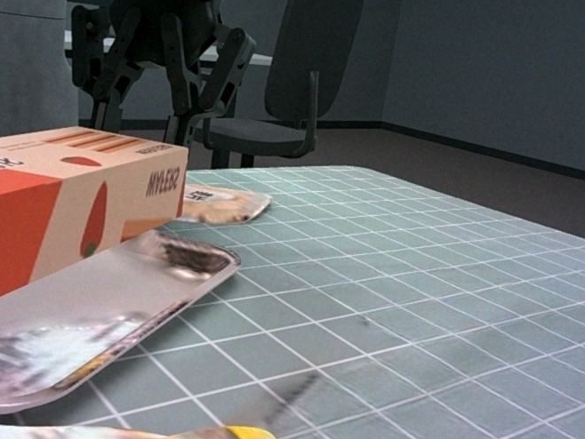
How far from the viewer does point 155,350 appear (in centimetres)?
37.2

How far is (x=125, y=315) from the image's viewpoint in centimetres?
40.6

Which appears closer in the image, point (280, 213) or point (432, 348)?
point (432, 348)

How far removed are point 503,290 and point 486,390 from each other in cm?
18.1

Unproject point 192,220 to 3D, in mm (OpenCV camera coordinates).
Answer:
(-87, 1, 608)

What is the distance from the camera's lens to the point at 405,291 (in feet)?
1.690

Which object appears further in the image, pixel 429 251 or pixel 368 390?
pixel 429 251

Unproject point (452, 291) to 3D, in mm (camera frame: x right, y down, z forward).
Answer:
(121, 54, 528)

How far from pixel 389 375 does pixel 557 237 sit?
0.423 meters

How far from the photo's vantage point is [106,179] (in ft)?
1.244

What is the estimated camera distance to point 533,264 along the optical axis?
0.628 meters

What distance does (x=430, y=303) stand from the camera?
0.498m

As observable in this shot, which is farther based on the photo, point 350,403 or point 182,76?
point 182,76

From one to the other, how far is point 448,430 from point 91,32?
36.3 centimetres

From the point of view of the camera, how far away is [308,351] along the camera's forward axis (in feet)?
1.303

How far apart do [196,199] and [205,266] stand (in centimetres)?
15.3

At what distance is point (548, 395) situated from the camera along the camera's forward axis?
1.269 ft
